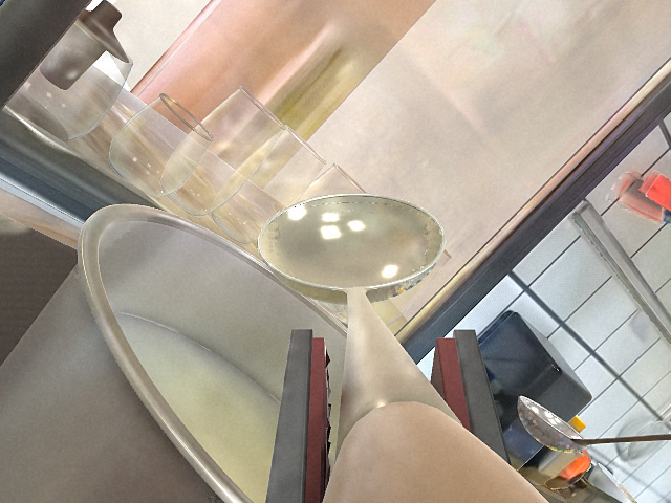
From where this photo was taken, how far away is the spot at pixel column 195, row 302?
55.5 cm

depth check: the large steel ladle at pixel column 362, row 233 vs the spot at pixel column 269, row 333, which is farther
the spot at pixel column 269, row 333

Please tell me the depth of the spot at pixel column 324, row 226 as seen from the camera.
43.9 cm

How far away from the viewer does the spot at pixel column 525, row 359 sit?
100.9 cm

Depth check: is the spot at pixel column 414, row 496 in front of the spot at pixel column 437, row 384 from the camera's point of view? Answer yes or no.
yes

Where along the depth axis is the spot at pixel column 169, row 361, counting from the camera?
51.1 cm

